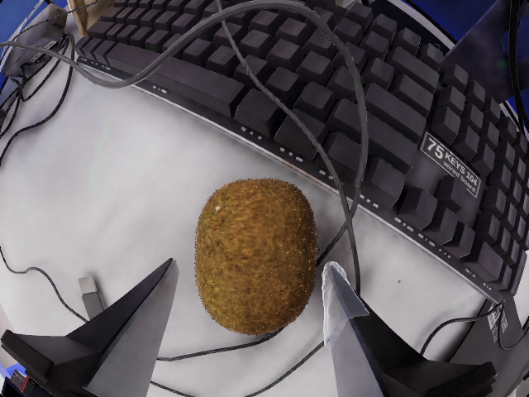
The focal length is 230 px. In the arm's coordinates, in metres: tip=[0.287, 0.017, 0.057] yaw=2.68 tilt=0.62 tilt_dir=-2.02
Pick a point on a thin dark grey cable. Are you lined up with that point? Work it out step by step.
Thin dark grey cable: at (361, 170)
Where the gripper would land if lowered vertically: (252, 266)
Gap right in the image ≈ 0.042 m
Gap up in the image ≈ 0.046 m
Image right, in the arm's axes = (cos(yaw), sin(yaw)) = (cos(2.68), sin(2.68)) = (-0.895, 0.445)
Image up, in the arm's axes = (-sin(yaw), cos(yaw)) = (-0.445, -0.895)
Move = gap right × image right + gap up × image up = 0.042 × (-0.895, 0.445) + 0.046 × (-0.445, -0.895) = (-0.058, -0.022) m
Target = tip + move = (0.287, 0.017) + (-0.058, -0.022) = (0.229, -0.005) m
Distance to move = √((-0.058)² + (-0.022)²) = 0.062 m
Lined up (within 0.02 m)? 0.062 ≥ 0.02, so no
